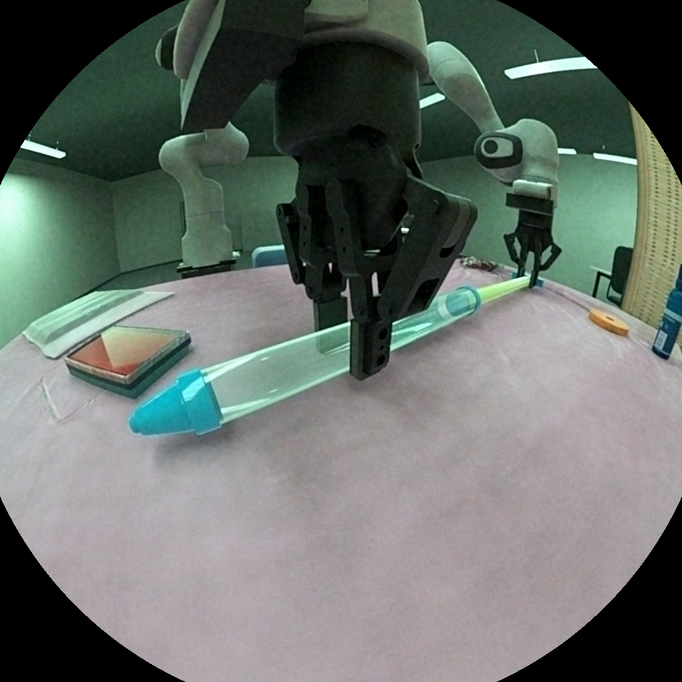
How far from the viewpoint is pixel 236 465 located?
103 mm

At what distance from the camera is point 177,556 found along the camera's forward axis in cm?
5.8

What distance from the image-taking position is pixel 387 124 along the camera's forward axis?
0.076 m

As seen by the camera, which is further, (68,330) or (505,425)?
(68,330)

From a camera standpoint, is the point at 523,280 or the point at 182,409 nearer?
the point at 182,409

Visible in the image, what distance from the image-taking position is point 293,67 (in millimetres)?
64

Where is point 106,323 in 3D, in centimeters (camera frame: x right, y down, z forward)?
(-32.7, -2.5, 25.5)

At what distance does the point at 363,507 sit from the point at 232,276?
0.484m

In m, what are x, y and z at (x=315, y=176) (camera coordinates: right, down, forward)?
(-0.014, -0.088, 0.118)

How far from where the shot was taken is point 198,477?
0.094m

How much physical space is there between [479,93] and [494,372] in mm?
631

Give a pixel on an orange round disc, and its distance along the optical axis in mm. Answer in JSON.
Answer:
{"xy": [611, 326], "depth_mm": 245}

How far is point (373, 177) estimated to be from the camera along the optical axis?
0.295ft

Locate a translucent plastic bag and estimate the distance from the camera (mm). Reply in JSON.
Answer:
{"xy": [98, 313], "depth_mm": 291}

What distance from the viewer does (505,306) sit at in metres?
0.320

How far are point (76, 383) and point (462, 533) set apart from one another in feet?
0.959

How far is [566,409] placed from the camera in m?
0.126

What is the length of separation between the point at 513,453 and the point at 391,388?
84mm

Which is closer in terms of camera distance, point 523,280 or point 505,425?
point 505,425
